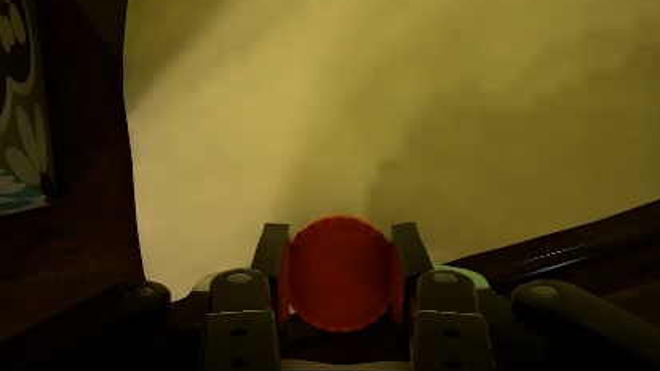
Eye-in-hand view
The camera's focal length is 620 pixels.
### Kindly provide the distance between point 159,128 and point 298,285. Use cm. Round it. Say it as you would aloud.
Nine centimetres.

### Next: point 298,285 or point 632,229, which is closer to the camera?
Point 298,285.

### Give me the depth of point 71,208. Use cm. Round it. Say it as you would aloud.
Twenty-two centimetres.

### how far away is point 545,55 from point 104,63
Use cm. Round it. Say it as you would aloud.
Seventeen centimetres.

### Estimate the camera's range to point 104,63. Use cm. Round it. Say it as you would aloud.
Twenty-three centimetres.

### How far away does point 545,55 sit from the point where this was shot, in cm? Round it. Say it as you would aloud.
Twenty-four centimetres.

